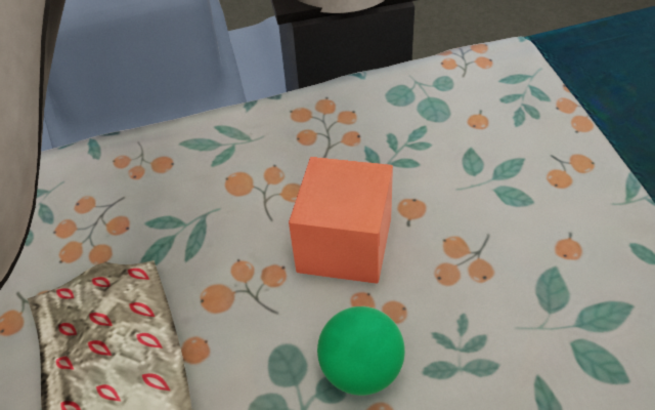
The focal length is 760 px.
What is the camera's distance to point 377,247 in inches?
22.77

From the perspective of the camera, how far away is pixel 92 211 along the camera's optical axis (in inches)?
26.76

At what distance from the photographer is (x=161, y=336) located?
0.587 meters

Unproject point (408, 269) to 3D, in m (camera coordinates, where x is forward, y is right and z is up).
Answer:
(0.625, 0.067, -0.053)

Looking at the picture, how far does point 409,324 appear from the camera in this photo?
1.941 feet

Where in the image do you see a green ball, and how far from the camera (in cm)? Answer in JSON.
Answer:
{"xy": [361, 351], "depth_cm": 51.4}

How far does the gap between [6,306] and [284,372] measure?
23.8 centimetres

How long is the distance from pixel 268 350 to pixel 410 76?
336 mm

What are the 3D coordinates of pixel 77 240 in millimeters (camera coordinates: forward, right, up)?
(660, -217, -31)

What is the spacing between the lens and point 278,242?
2.127 feet

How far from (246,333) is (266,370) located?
0.037 m

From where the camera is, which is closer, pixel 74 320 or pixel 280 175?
pixel 74 320

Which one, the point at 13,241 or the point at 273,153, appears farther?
the point at 273,153

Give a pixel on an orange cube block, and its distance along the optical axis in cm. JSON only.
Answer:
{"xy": [331, 227], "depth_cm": 57.1}

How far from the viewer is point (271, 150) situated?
718 mm

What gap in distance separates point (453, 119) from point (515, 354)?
0.834 ft

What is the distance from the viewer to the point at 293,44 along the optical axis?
0.870 m

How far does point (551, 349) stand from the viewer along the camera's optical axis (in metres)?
0.573

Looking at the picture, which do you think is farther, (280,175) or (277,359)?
(280,175)
